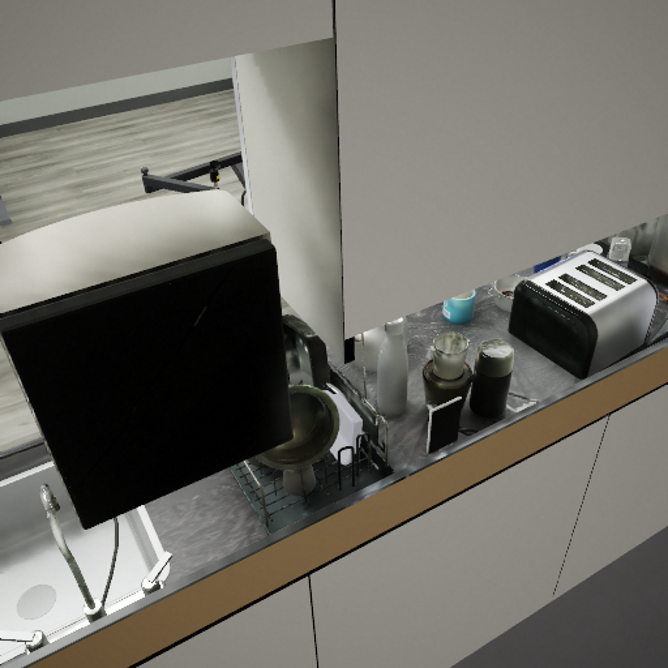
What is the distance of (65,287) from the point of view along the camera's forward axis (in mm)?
786

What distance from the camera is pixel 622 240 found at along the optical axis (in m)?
1.86

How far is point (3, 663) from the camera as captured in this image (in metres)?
1.15

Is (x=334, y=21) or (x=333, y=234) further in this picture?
(x=333, y=234)

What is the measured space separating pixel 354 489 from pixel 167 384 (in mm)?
621

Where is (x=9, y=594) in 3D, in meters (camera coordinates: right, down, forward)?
(-0.687, 0.551, 1.425)

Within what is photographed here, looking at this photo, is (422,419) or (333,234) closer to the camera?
(333,234)

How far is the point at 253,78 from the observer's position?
3.192 feet

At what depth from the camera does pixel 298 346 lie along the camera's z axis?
1.60 m

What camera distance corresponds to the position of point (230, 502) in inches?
54.98

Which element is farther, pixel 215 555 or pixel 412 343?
pixel 412 343

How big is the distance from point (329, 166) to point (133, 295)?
29.2cm

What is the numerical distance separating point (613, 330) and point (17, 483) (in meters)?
1.40

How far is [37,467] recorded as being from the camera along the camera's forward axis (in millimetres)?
1486

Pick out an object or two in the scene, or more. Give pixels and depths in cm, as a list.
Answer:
- bottle (392,364): 148.0 cm
- black coffee grinder (500,359): 145.7 cm

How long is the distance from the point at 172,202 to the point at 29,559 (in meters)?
0.98

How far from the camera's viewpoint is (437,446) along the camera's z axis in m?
1.30

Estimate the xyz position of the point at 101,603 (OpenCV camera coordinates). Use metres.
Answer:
(-0.403, 0.466, 1.164)
